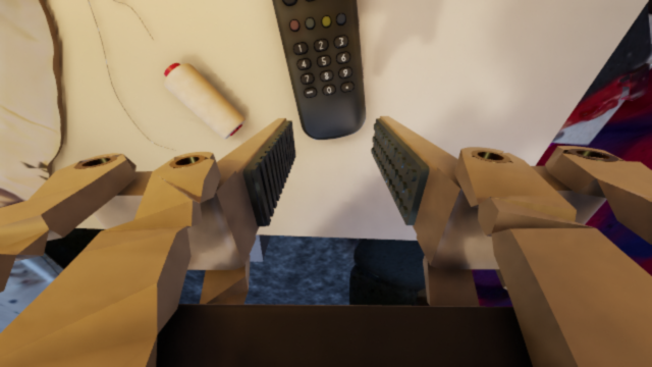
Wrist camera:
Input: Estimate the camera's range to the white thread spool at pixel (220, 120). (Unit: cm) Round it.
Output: about 15 centimetres
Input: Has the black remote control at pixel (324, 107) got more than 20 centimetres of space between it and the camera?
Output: no
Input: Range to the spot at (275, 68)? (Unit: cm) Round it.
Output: about 15 centimetres
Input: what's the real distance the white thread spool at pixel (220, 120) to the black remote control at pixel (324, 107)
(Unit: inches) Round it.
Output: about 3 inches
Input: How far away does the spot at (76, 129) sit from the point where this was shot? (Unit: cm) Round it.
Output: about 18 centimetres
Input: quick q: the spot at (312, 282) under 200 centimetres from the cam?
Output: yes
